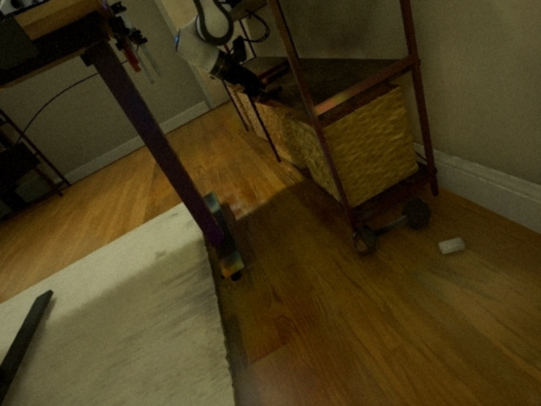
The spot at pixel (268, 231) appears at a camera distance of 124.9 cm.
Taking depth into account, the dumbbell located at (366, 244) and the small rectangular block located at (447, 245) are 21.3 cm apart.
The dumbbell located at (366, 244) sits 89.5 cm from the camera.
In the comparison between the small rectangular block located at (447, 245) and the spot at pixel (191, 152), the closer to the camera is the small rectangular block located at (447, 245).
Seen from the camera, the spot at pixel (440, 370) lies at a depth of 61.1 cm.
